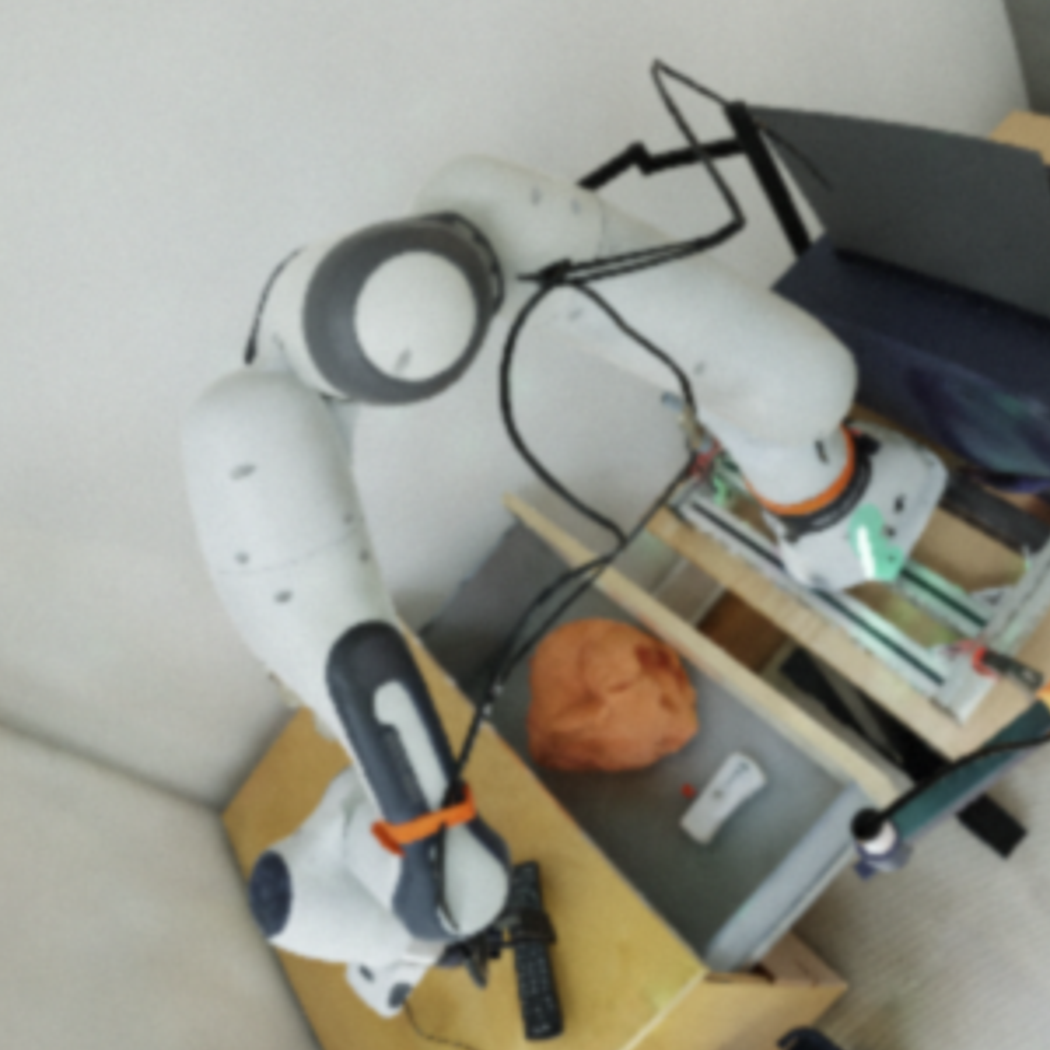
Of the two, the black remote control located at (533,1013) and the orange cloth, the one nearest the camera is the black remote control.
The Euclidean distance from the orange cloth located at (628,712) to the black remote control located at (533,1013) measures forty-one centimetres.
The orange cloth is roughly twenty-four centimetres across.
